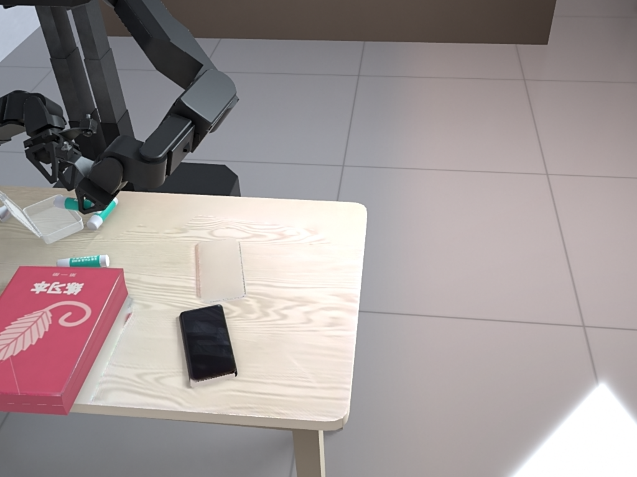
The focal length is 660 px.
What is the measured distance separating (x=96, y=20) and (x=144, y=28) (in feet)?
1.144

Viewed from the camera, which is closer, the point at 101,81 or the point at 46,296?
the point at 46,296

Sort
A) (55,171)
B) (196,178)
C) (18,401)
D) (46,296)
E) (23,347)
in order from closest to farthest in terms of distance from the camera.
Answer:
(18,401)
(23,347)
(46,296)
(55,171)
(196,178)

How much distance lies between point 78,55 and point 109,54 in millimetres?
95

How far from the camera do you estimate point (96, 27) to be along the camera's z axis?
65.76 inches

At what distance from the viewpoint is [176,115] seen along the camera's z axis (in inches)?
51.00

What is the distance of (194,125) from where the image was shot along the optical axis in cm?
130.2

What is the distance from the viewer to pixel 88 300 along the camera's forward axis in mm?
1186

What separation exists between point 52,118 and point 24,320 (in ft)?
1.452

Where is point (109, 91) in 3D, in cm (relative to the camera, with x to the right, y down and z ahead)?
(-55.6, -39.1, 176.0)

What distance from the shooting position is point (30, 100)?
136.3cm

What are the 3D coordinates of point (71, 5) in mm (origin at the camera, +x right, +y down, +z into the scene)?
(-552, -521, 1477)

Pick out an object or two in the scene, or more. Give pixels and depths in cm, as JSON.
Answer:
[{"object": "black phone", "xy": [208, 331], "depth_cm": 118.2}, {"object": "clear plastic box", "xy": [45, 215], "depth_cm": 147.6}]

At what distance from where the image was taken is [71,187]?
137.3cm

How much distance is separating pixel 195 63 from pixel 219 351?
63.7 centimetres

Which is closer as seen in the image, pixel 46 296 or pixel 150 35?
pixel 46 296

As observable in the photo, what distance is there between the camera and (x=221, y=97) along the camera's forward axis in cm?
135.8

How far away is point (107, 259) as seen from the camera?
4.379 ft
